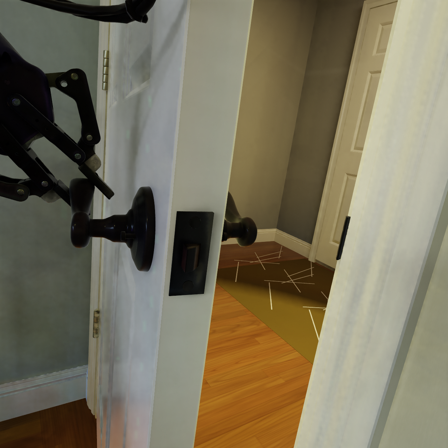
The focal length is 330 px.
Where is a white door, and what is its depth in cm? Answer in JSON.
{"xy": [159, 254], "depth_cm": 21.0}
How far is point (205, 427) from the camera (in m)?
1.138
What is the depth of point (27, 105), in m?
0.247
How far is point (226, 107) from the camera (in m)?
0.188
